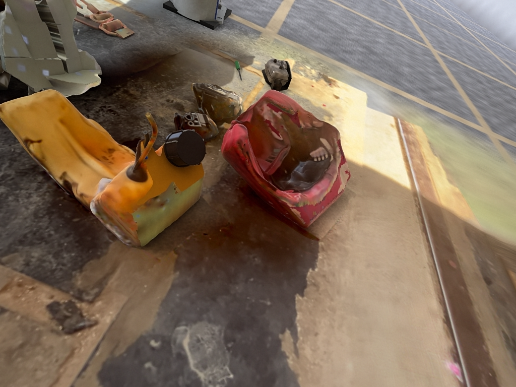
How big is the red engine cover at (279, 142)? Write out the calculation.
True span ≈ 23.3 cm
Edges: (247, 109), (335, 201)
Span in the image = √((335 - 247)² + (201 - 109)²) = 127 px
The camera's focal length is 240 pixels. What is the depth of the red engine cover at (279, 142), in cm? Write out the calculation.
Distance = focal length × true span / span in the image = 240 × 23.3 / 127 = 44.0 cm
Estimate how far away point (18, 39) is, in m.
0.359
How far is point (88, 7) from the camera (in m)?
0.587
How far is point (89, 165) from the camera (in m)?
0.334
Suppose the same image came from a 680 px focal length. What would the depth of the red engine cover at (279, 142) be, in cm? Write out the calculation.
Distance = focal length × true span / span in the image = 680 × 23.3 / 127 = 124.8 cm
